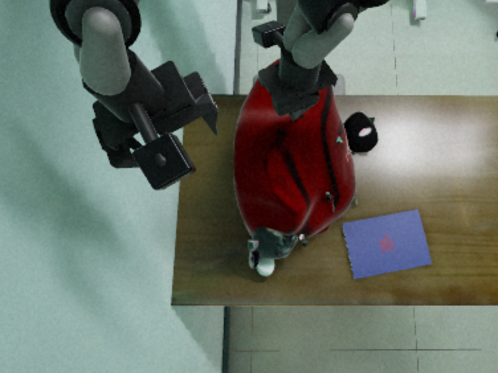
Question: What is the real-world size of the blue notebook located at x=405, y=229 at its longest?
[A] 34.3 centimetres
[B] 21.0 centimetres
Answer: [B]

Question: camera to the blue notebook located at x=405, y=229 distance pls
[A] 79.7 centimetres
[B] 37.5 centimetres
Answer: [A]

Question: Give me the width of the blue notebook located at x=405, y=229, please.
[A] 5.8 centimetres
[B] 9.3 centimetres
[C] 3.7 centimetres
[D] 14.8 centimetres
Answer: [D]

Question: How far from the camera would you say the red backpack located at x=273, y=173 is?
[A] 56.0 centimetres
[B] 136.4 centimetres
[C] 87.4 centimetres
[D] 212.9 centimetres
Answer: [A]

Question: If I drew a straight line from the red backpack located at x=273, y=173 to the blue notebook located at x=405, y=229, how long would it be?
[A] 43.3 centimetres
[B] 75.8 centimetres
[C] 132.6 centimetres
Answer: [A]

